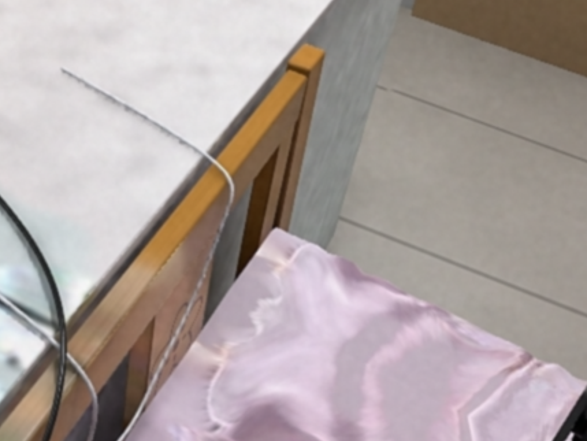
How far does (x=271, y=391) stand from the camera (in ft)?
2.921

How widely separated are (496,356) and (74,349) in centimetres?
52.1

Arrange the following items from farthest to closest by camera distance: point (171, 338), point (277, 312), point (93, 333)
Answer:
point (277, 312) > point (171, 338) > point (93, 333)

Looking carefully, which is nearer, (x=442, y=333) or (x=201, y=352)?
(x=201, y=352)

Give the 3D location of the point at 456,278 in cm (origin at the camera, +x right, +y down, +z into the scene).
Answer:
(35.5, 12.7, 200.6)

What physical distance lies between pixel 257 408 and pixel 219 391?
41 millimetres

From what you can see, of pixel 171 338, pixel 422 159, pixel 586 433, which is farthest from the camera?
pixel 422 159

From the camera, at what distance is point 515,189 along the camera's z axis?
2.299 meters

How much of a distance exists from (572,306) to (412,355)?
113.6 centimetres

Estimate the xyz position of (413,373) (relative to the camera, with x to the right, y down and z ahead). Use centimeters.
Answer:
(12.5, 15.9, 95.5)

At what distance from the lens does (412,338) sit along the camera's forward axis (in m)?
0.990

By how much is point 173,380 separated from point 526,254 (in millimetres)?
1396

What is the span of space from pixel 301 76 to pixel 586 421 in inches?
21.23

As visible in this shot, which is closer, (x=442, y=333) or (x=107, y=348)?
(x=107, y=348)

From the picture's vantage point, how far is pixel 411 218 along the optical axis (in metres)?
2.142

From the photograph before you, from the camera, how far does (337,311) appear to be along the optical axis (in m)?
0.995

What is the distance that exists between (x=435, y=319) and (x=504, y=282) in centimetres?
104.9

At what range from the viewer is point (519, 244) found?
213.4 cm

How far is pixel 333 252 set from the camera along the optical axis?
2.006 m

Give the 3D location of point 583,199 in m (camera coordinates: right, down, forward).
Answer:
(0.732, -0.053, 2.316)

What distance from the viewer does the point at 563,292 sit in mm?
2029

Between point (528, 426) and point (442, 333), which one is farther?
point (442, 333)

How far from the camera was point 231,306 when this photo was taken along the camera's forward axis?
957 millimetres
